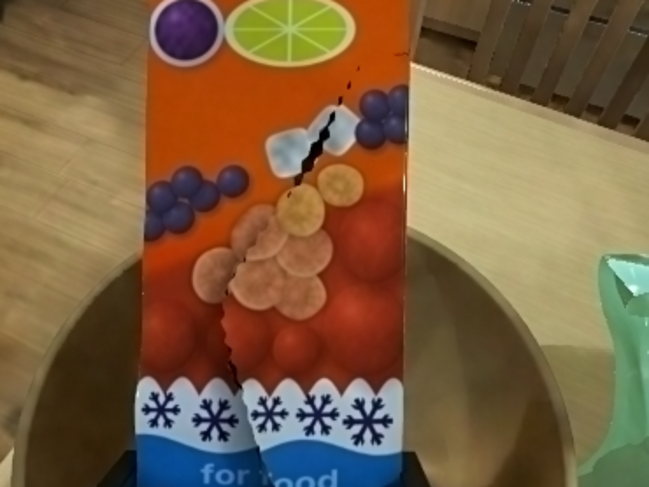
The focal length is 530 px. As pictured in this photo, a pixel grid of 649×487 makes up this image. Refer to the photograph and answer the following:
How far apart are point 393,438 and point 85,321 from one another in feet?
0.644

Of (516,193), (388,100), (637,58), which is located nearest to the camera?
(388,100)

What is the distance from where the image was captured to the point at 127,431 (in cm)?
30.9

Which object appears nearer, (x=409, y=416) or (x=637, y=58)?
(x=409, y=416)

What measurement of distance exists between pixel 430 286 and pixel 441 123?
10.41 inches

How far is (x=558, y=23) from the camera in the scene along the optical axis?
149.6cm

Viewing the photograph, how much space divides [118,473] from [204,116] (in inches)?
4.03

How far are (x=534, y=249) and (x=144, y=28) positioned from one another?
176.3cm

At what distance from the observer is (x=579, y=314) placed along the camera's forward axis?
0.425 metres

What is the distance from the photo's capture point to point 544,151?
52.3cm

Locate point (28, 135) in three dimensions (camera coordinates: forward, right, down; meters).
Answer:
(1.577, -0.873, -0.312)

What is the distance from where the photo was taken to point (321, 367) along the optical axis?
140 millimetres

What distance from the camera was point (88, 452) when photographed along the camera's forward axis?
0.916 feet

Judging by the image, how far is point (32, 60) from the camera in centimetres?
176.2

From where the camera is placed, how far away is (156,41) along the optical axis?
15.8 centimetres

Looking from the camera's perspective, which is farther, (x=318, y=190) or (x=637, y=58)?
(x=637, y=58)

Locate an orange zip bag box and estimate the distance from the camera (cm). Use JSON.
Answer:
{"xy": [295, 338], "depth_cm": 14.0}

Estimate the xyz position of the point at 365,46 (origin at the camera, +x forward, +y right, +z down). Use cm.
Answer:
(15.9, 1.2, -5.6)
